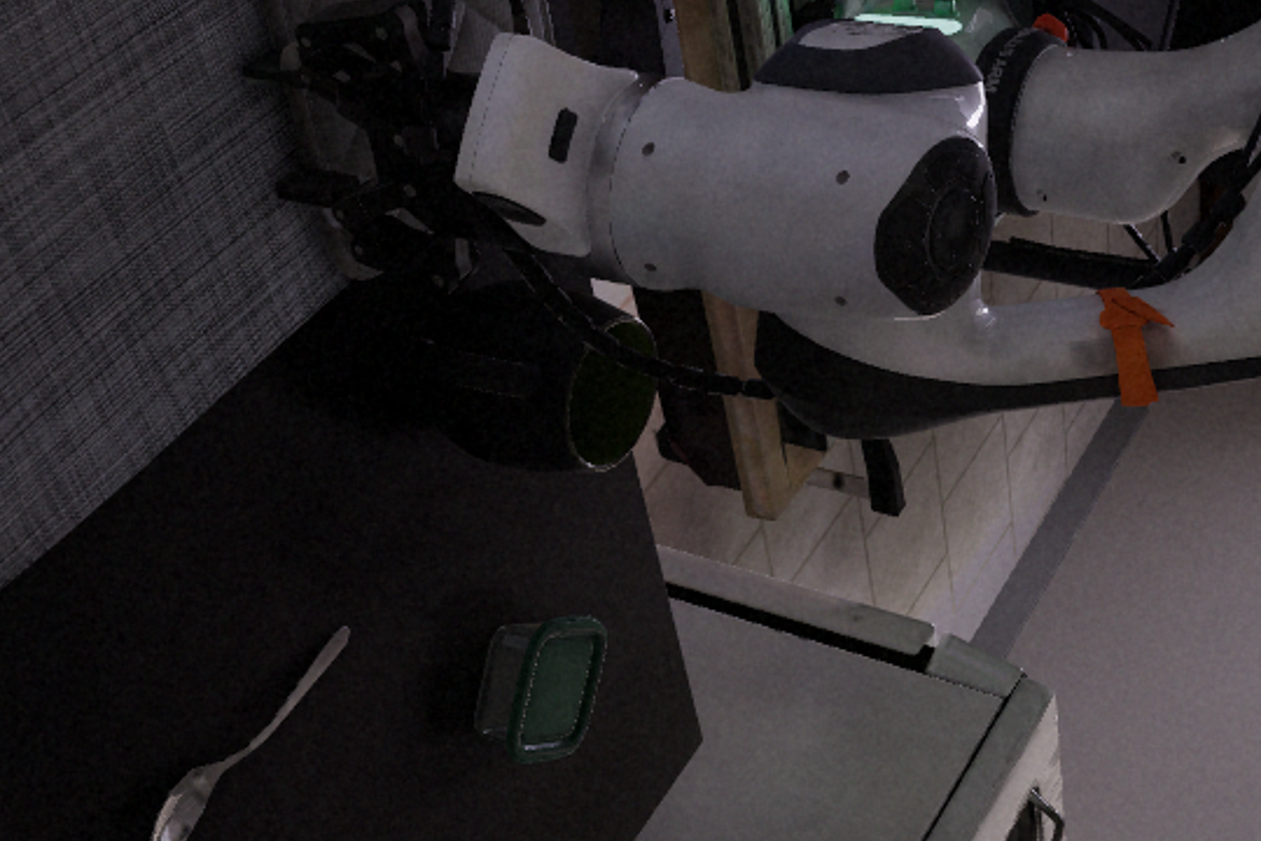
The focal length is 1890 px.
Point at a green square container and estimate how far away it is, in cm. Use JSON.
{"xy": [540, 713], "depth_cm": 116.0}
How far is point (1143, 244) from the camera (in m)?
1.303
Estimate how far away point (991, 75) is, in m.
1.229
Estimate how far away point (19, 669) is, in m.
0.849
